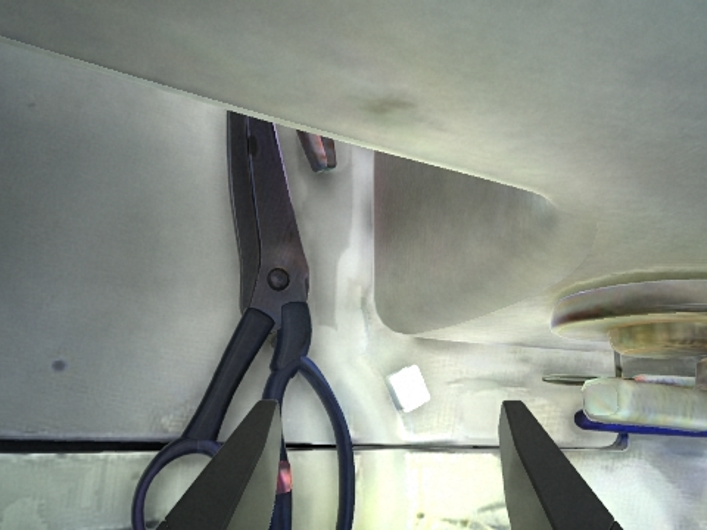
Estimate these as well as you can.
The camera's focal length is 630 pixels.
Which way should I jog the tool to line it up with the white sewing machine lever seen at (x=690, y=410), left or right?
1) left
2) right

2) right

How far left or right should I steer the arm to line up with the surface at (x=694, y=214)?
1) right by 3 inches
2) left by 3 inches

1) right by 3 inches

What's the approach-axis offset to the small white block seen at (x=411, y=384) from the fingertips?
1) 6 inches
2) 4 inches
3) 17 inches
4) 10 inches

2) 4 inches

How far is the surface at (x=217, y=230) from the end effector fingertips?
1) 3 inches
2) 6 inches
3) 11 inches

2) 6 inches

